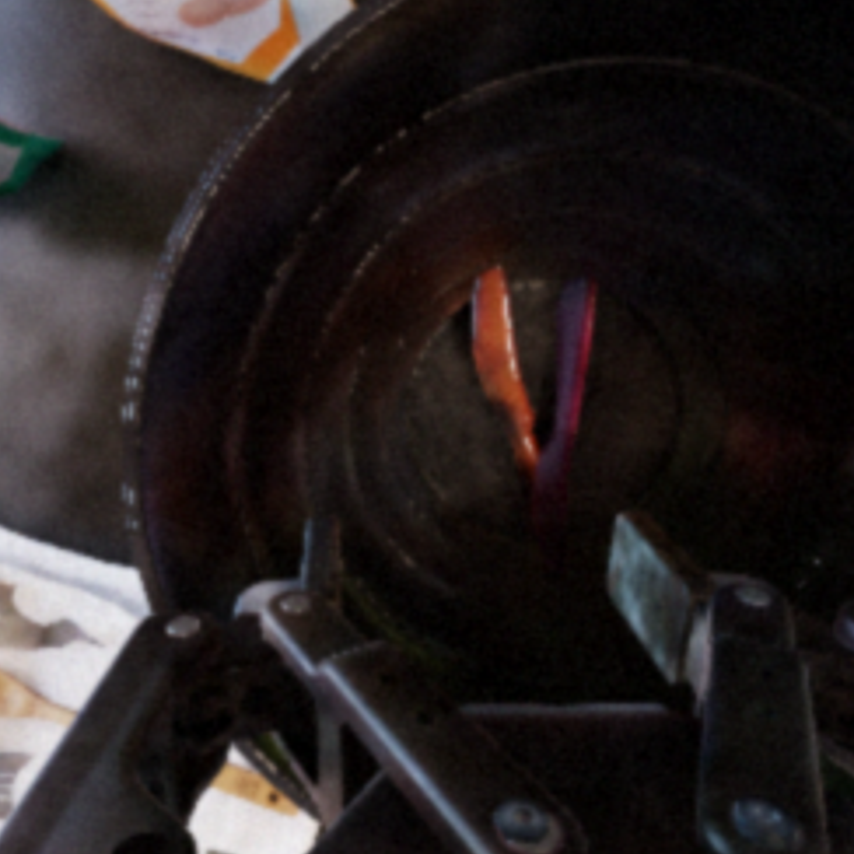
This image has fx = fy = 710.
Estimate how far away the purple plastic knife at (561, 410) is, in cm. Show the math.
True size ≈ 17.0 cm
Edge pixels: (545, 562), (577, 276)
Size in pixels = √((577 − 545)² + (562 − 276)²) = 288 px
Distance from the camera = focal length × true size / size in pixels = 710 × 17.0 / 288 = 41.9 cm
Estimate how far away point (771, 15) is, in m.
0.191
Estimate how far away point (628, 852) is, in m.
0.076
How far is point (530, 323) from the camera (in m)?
0.443
